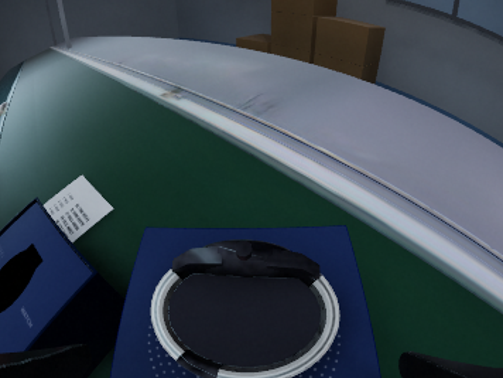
1. distance from fingertips to the watch (cm)?
around 3.0 cm
2. Determine if the end effector, advanced 5 cm along its pointing direction, would still be short of pixel (222, 256).
no
3. What's the left-right separation from the fingertips to pixel (190, 166) (cm)?
left by 8.0 cm
4. Does the extended centerline of the gripper come within 1 cm of pixel (222, 256)?
no
5. up or down, end-effector frame, gripper line to pixel (190, 166), how far
In cm, please.
up by 10.8 cm
6. how much further does the gripper need to advance to be level with pixel (190, 166)
In cm, please.
around 24.4 cm
